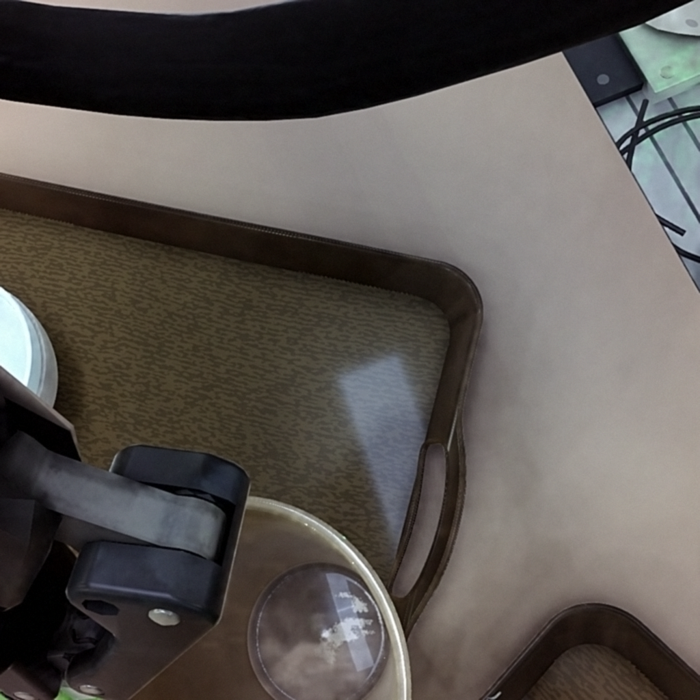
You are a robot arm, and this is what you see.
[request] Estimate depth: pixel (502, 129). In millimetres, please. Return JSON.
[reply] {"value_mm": 489}
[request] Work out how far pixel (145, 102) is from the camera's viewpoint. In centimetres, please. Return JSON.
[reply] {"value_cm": 14.3}
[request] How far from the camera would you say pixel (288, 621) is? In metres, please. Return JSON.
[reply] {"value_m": 0.331}
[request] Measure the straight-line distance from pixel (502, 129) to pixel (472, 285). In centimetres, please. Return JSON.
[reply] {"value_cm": 12.2}
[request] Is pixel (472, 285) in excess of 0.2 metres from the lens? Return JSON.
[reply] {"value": true}
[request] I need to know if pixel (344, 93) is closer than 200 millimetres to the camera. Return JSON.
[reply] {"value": true}
